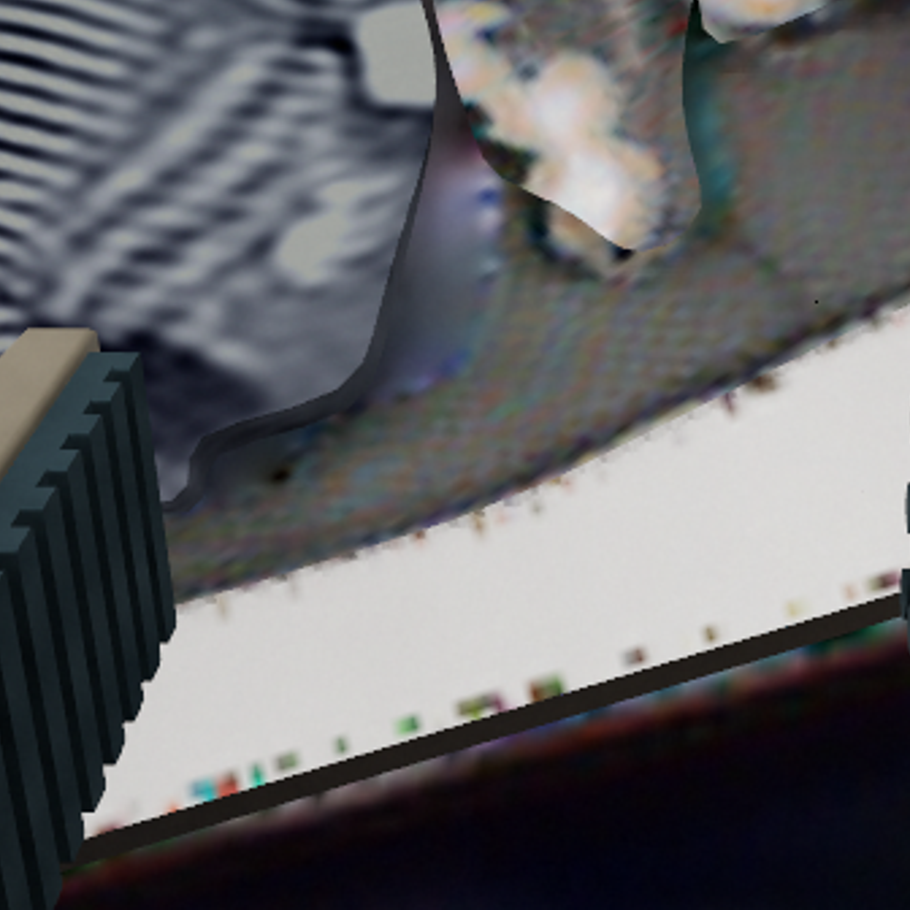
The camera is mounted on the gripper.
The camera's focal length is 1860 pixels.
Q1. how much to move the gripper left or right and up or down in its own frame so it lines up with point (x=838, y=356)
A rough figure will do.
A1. To line the gripper up with point (x=838, y=356) in its own frame, it should move 4 centimetres to the right and 7 centimetres down.

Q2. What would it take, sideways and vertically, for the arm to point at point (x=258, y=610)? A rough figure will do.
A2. 6 centimetres to the left and 11 centimetres down, roughly.

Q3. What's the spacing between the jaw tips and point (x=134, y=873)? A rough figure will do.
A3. The gap is 25 centimetres.

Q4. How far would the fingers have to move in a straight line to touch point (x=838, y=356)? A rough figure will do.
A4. About 20 centimetres.

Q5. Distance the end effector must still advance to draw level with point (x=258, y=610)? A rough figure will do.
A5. Approx. 16 centimetres.

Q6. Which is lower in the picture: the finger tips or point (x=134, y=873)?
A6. In the picture, point (x=134, y=873) appears lower than the finger tips.

